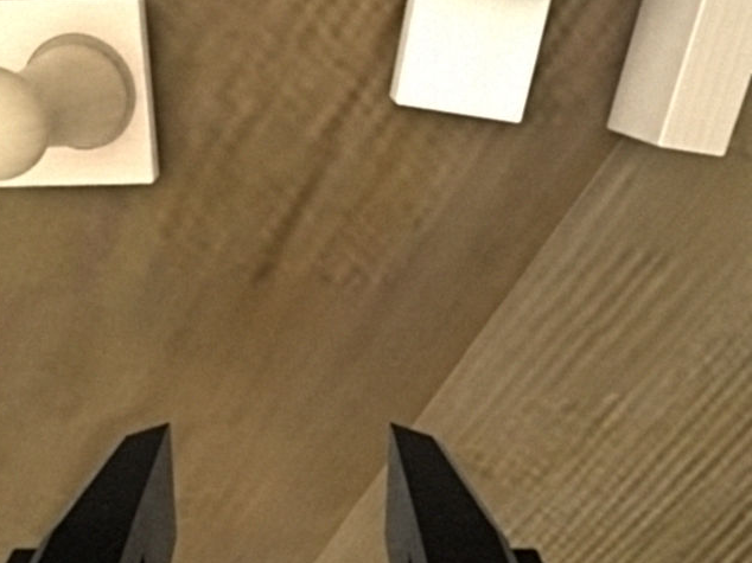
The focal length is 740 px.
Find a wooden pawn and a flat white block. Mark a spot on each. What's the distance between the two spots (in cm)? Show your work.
Wooden pawn: pixel (83, 100), depth ≈ 15.4 cm
Flat white block: pixel (459, 55), depth ≈ 17.1 cm
Difference in the image plane ≈ 8.3 cm
Depth difference = 17.1 - 15.4 = 1.7 cm
Distance = √(difference in the image plane² + depth difference²) = √(8.3² + 1.7²) = 8.5 cm
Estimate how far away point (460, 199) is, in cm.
19.7
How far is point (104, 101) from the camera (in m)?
0.165
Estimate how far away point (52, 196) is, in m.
0.198
